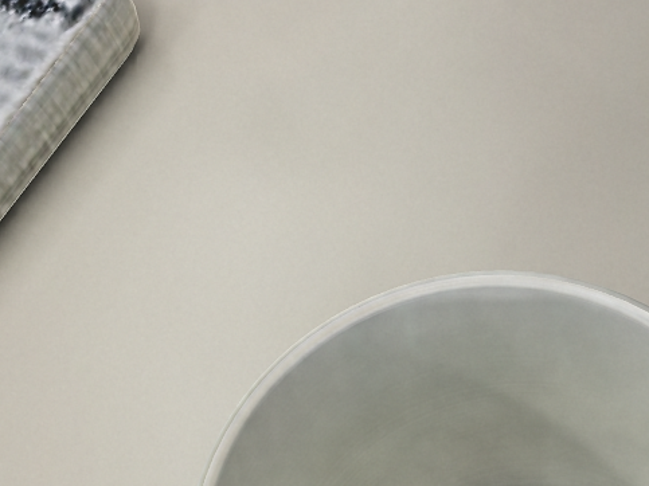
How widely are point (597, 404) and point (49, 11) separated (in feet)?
0.738

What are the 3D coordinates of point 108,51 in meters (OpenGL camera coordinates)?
(-0.068, 0.060, -0.350)

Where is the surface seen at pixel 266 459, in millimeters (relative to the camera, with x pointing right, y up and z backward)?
(-10, -36, -179)

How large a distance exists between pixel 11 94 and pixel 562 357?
0.687 feet

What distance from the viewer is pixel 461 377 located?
0.658ft

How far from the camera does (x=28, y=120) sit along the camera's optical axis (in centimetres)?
33.2

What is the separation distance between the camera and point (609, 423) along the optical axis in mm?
210

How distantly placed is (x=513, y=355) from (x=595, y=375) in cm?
1.5

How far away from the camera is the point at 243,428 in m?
0.165

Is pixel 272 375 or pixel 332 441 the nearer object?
pixel 272 375

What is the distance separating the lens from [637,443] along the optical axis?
8.33 inches

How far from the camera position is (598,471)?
22.6 centimetres

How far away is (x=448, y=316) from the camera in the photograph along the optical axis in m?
0.176

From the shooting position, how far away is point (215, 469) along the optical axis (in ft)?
0.528

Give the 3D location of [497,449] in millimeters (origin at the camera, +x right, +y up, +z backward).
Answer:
(37, -43, -229)

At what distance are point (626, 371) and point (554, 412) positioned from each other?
3.7 centimetres

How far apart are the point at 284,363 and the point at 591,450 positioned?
0.086 m

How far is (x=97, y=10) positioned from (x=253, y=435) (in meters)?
0.209

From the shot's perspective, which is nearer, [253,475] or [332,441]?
[253,475]

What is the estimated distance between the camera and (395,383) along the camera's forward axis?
195 millimetres
